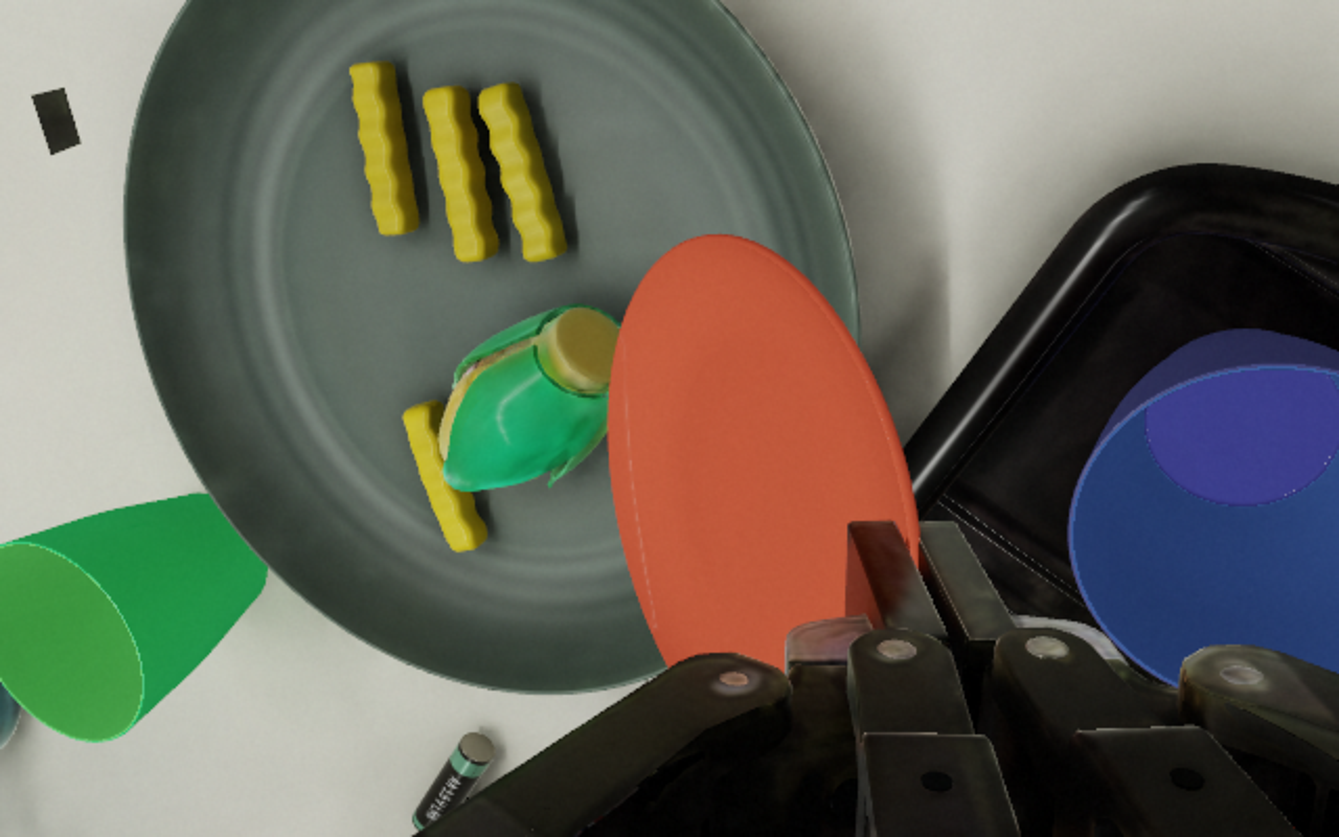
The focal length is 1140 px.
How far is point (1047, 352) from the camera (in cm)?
28.5
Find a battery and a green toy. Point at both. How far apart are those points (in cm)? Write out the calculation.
Battery: pixel (444, 785), depth ≈ 43.7 cm
Green toy: pixel (498, 425), depth ≈ 32.5 cm
Gap in the image plane ≈ 14.4 cm
Depth gap = 43.7 - 32.5 = 11.2 cm
Total distance = sqrt(gap in the image plane^2 + depth gap^2) = sqrt(14.4^2 + 11.2^2) = 18.2 cm
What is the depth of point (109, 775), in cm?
53.7
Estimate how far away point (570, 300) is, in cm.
35.7
